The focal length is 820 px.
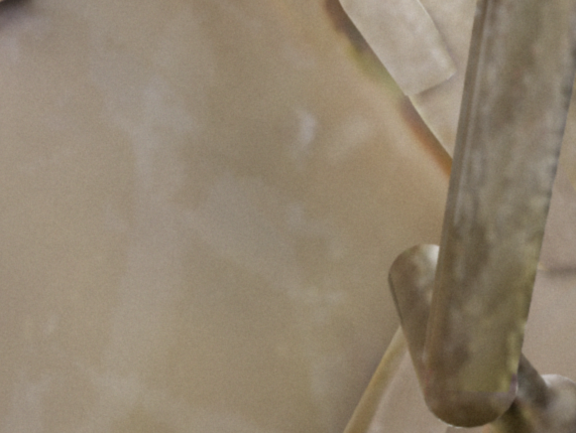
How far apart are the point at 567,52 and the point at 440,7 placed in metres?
0.23

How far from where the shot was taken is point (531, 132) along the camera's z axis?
201 millimetres

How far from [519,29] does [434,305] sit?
76 mm

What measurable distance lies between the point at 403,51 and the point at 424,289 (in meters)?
0.19

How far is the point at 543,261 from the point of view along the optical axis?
47.7 centimetres

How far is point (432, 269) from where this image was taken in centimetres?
27.1

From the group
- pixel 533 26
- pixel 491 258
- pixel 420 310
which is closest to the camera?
pixel 533 26

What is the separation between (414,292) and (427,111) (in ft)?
0.67

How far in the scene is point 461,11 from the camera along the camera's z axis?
41.7 cm

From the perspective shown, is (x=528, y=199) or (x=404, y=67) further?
(x=404, y=67)

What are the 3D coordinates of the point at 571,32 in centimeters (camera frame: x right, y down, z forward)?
(6.7, -4.4, 19.3)

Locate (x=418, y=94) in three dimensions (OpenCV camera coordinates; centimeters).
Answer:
(7.1, -6.6, 44.4)

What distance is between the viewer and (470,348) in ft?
0.73

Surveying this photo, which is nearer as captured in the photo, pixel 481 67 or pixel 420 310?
pixel 481 67

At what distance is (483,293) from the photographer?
0.708 feet

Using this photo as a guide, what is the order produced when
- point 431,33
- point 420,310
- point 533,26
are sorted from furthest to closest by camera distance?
1. point 431,33
2. point 420,310
3. point 533,26

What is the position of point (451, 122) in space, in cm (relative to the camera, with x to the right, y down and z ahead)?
(8.8, -5.1, 44.2)

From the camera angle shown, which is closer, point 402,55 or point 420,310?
point 420,310

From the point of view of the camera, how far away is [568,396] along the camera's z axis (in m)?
0.28

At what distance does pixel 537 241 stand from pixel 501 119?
35 millimetres

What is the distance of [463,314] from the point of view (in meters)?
0.22

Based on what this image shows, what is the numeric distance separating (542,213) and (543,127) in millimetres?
23

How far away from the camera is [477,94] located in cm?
19.9
